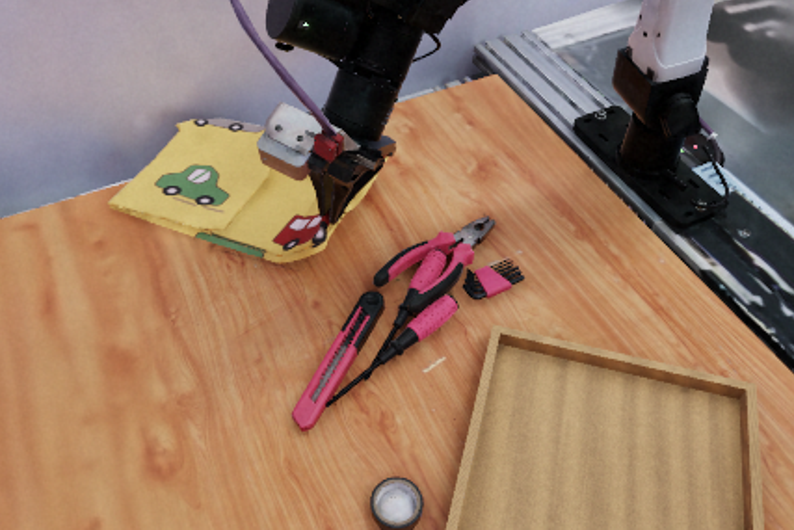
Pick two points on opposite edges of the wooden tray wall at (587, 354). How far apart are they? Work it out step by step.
Physical span ~ 21.4 cm
Endpoints: (500, 334), (745, 391)
Span in the image = sqrt((745 - 500)**2 + (391 - 334)**2) = 252 px
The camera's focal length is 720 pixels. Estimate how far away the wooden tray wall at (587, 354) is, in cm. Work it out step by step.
Depth = focal length * physical span / span in the image = 720 * 21.4 / 252 = 61.1 cm
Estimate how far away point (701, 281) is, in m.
0.73
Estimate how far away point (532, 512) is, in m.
0.57
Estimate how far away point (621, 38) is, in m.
1.02
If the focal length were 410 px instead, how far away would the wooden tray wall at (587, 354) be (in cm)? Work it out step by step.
Depth = focal length * physical span / span in the image = 410 * 21.4 / 252 = 34.8 cm
